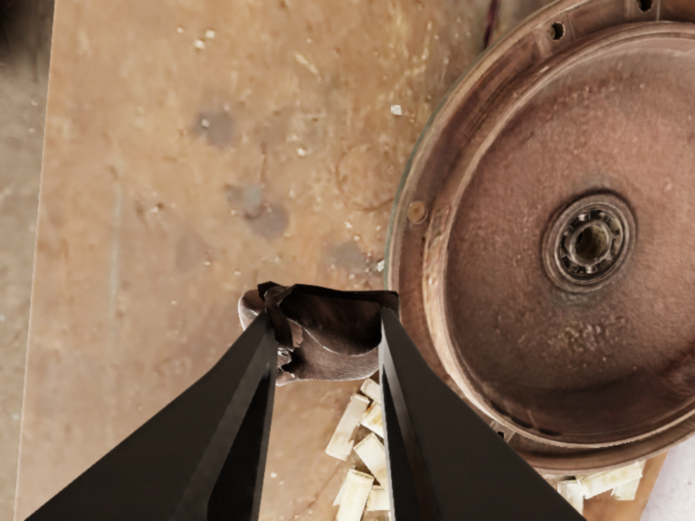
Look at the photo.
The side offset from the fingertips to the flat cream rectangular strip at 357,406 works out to one centimetre right.
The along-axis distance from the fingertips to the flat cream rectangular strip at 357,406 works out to four centimetres.
